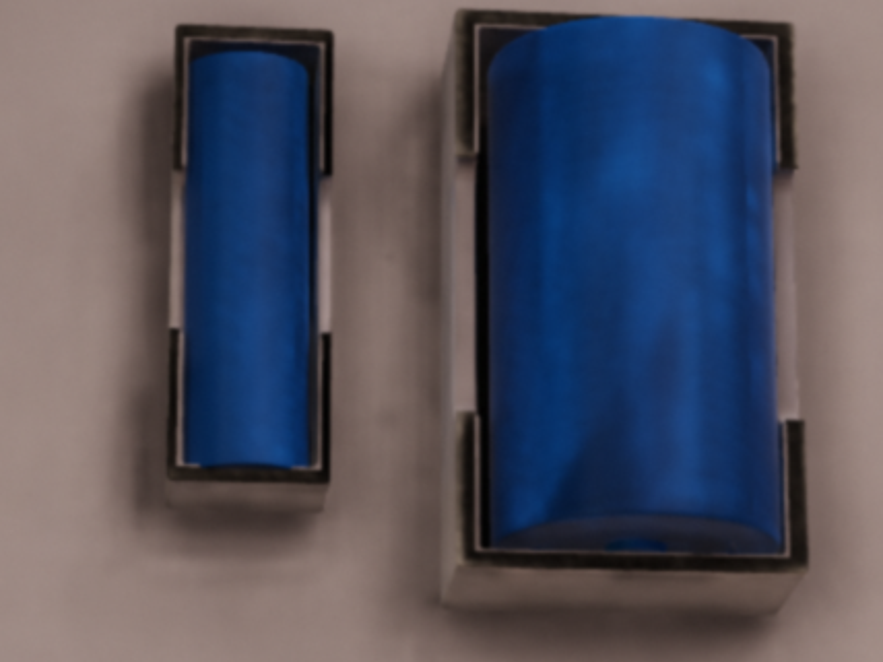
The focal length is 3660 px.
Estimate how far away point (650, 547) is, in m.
0.41
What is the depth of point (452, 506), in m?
0.41
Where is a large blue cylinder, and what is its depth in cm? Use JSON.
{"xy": [632, 374], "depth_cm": 39.7}
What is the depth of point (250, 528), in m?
0.42
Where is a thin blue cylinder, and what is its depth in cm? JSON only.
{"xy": [248, 320], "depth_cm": 41.1}
